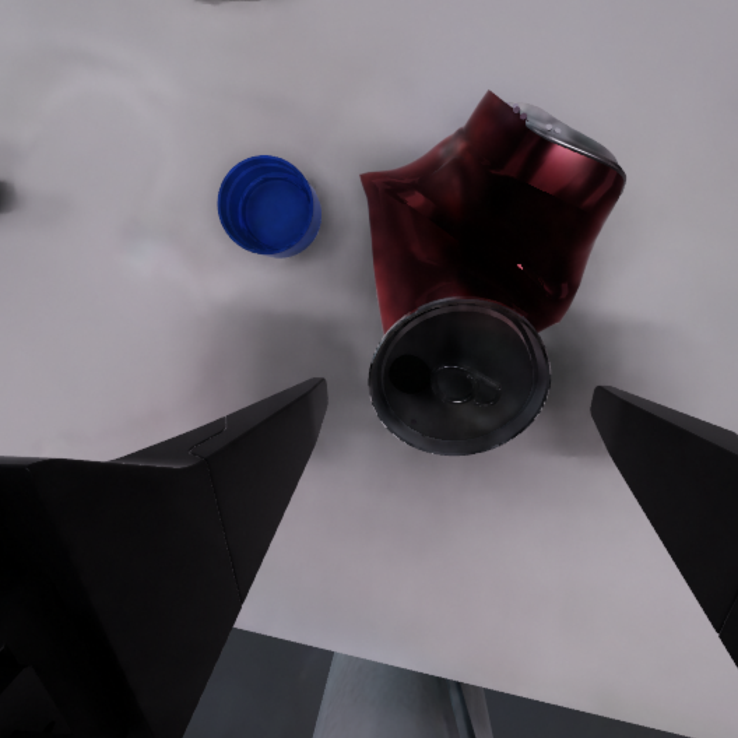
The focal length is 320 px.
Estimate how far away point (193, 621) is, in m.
0.055
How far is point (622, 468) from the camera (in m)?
0.088
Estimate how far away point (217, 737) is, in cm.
98.9
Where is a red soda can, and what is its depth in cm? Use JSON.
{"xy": [480, 217], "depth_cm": 10.8}
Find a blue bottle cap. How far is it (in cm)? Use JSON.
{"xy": [252, 211], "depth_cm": 14.3}
